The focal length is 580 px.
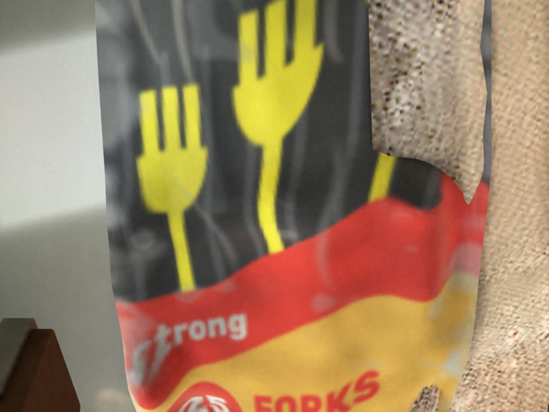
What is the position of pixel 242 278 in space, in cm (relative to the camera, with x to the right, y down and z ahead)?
(-0.6, 1.4, 11.1)

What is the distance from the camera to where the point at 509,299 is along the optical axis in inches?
5.11

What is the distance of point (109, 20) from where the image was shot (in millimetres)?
90

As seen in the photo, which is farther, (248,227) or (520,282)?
(520,282)

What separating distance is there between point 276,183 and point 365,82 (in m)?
0.025

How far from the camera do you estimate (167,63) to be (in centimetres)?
9.3

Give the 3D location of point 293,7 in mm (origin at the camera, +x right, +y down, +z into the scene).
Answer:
(3, -32, 94)

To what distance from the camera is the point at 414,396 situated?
13.3 cm

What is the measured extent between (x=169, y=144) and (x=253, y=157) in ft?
0.047

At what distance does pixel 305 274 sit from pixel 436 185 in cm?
3.0

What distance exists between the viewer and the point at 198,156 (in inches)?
3.88

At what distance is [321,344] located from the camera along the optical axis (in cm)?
11.7

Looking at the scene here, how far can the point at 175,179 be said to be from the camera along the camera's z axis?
100mm

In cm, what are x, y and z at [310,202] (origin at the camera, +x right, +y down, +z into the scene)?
(0.6, -0.1, 10.2)

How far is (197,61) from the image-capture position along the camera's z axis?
0.093m

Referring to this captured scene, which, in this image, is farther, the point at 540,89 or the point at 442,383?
the point at 442,383

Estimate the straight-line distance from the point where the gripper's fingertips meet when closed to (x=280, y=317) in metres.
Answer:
0.016

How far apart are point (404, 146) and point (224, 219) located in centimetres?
3.7

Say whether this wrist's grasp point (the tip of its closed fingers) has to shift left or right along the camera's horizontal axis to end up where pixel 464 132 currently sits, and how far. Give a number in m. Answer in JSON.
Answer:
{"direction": "right", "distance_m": 0.030}

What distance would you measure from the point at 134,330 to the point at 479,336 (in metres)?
0.078

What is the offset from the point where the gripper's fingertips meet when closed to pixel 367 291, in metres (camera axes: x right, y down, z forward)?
(0.012, -0.001, 0.014)

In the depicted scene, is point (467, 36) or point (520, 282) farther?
point (520, 282)

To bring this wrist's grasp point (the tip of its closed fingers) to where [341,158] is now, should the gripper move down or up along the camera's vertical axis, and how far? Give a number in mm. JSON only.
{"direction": "up", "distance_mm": 26}

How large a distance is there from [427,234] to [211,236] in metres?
0.040

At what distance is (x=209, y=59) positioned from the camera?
0.093 metres
